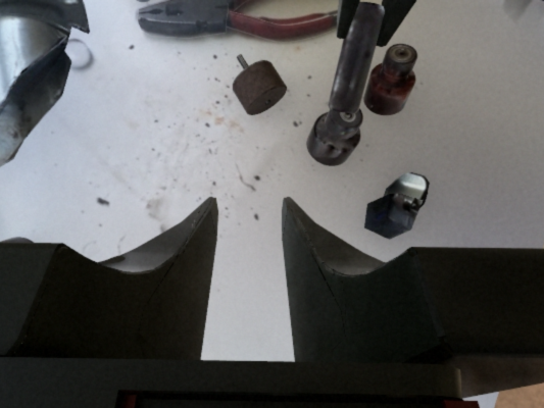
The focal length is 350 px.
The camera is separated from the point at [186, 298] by 4 inches.
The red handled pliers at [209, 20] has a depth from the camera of 11 inches.
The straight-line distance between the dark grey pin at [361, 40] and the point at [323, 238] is 3 inches.
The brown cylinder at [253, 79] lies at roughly 10 inches from the camera.
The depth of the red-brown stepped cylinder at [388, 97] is 11 inches.
